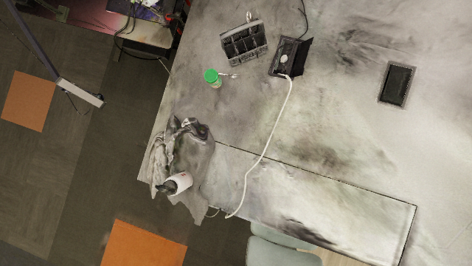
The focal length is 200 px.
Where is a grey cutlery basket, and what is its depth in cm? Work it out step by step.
Pixel: (245, 42)
Endpoints: (223, 50), (265, 34)
Apparent size = √((265 - 223)² + (50 - 34)²) = 45 px
Actual size ≈ 22.9 cm
Distance from the camera = focal length × actual size / apparent size = 200 × 22.9 / 45 = 101.8 cm
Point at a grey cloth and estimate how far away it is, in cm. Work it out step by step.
Pixel: (178, 139)
Endpoints: (148, 165), (206, 172)
Apparent size = √((206 - 148)² + (172 - 165)²) = 58 px
Actual size ≈ 34.1 cm
Distance from the camera = focal length × actual size / apparent size = 200 × 34.1 / 58 = 117.6 cm
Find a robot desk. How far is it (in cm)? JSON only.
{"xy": [110, 12], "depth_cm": 132.1}
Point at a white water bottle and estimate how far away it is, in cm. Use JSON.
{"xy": [184, 180], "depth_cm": 99.8}
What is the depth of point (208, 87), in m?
1.16
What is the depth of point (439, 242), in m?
0.98
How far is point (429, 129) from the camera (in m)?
1.00
